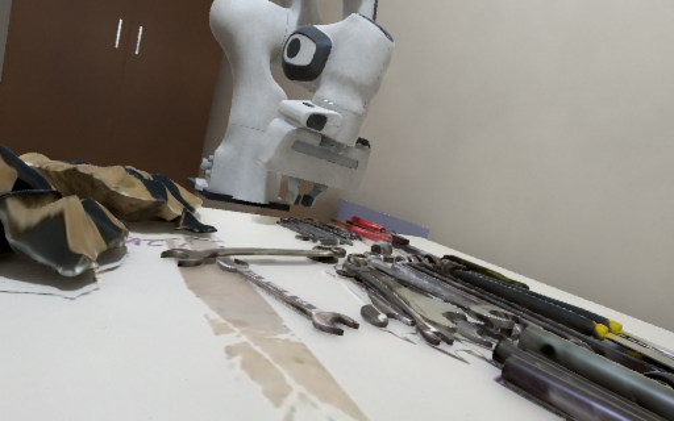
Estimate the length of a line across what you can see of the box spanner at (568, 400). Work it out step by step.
Real span: about 1.7 cm
Opposite edges: (563, 413), (576, 386)
Span in pixels = sqrt((576 - 563)^2 + (413 - 386)^2) = 30 px
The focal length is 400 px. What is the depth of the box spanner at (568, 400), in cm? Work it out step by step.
Distance from the camera = focal length * real span / span in pixels = 400 * 1.7 / 30 = 22.7 cm
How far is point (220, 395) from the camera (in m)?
0.172
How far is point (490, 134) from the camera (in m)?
0.822
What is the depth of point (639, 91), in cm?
60.9
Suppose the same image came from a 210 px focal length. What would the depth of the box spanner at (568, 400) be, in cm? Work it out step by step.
Distance from the camera = focal length * real span / span in pixels = 210 * 1.7 / 30 = 11.9 cm
